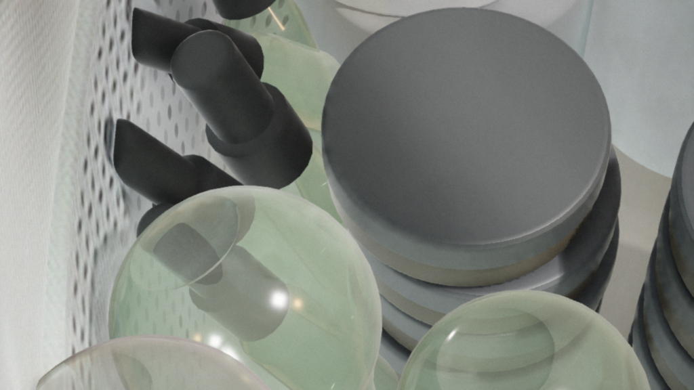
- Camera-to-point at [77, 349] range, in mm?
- 450 mm
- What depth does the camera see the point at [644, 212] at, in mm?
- 629 mm
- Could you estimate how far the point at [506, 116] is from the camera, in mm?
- 526 mm
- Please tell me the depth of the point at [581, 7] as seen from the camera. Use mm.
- 579 mm
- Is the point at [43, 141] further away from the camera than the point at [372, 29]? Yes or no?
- No
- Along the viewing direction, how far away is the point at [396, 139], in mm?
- 522 mm
